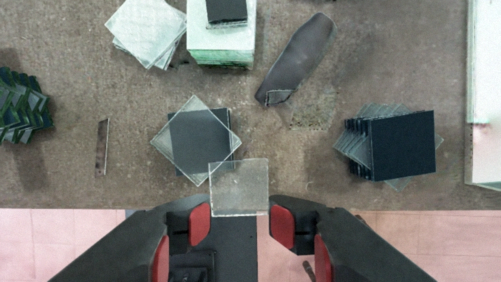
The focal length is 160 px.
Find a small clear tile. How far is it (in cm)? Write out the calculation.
Pixel: (244, 198)
Edge pixels: (209, 188), (268, 186)
Size in pixels = √((268 − 209)² + (188 − 186)²) = 59 px
True size ≈ 6.4 cm
Depth = focal length × true size ÷ size in pixels = 160 × 6.4 ÷ 59 = 17.4 cm
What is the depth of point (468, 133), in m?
0.26
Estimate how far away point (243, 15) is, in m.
0.18
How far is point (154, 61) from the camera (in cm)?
23.9
